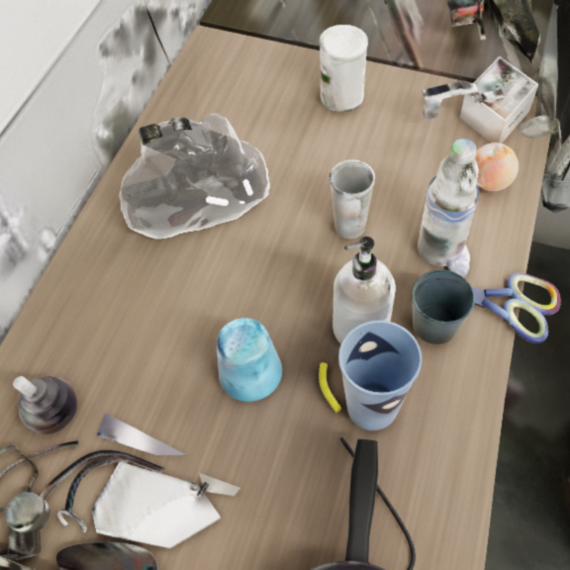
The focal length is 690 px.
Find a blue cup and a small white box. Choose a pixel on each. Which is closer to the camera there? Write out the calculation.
Blue cup: at (244, 350), depth: about 76.1 cm
Small white box: at (497, 116), depth: about 100.6 cm
Compare the depths: 76.1 < 100.6
Answer: blue cup
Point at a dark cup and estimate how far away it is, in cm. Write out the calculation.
Pixel: (442, 305)
Edge pixels: (443, 270), (443, 343)
Span in the image = 343 - 270 = 73 px
Physical span: about 9.2 cm
Distance from the camera = focal length * physical span / span in the image = 690 * 9.2 / 73 = 87.0 cm
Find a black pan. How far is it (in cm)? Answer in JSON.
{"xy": [361, 480], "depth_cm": 70.5}
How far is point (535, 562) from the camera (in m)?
1.41
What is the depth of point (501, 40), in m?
1.18
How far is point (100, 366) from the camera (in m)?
0.84
